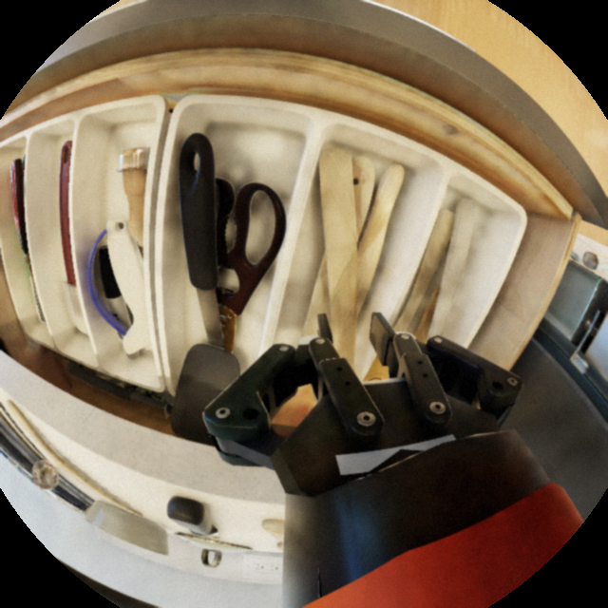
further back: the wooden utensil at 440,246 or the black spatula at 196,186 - the wooden utensil
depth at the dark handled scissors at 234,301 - 20.1 cm
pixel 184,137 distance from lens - 12.7 cm
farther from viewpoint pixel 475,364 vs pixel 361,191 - pixel 361,191
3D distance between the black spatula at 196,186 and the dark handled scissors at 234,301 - 9.9 cm
